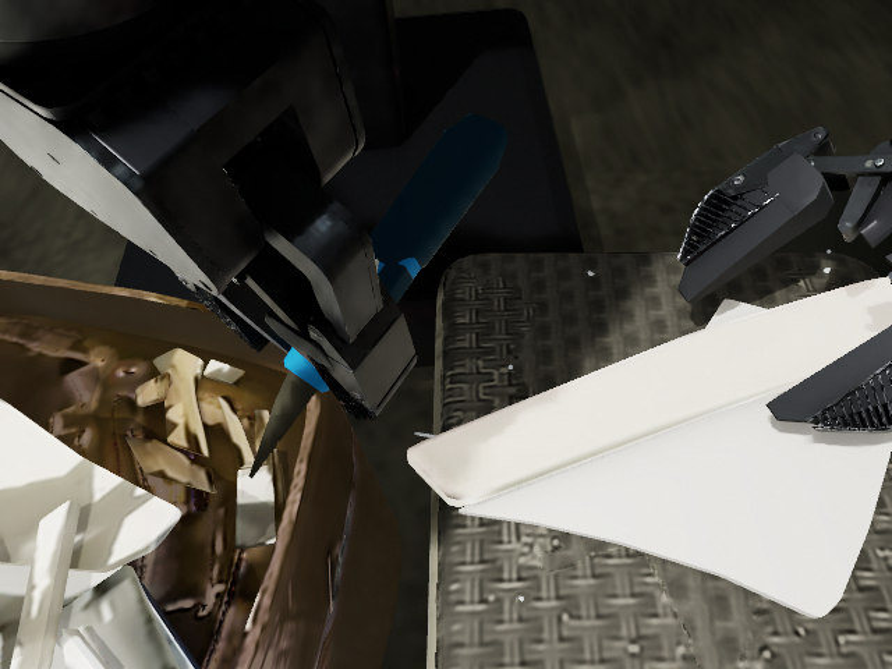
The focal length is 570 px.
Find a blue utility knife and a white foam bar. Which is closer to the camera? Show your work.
Blue utility knife: at (431, 186), depth ≈ 26.4 cm
White foam bar: at (728, 371), depth ≈ 32.7 cm
Depths: 26.4 < 32.7
Closer to the camera: blue utility knife
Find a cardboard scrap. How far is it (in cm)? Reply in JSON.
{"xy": [173, 464], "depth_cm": 40.8}
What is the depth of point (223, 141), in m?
0.108
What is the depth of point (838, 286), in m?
0.378
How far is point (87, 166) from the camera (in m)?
0.105
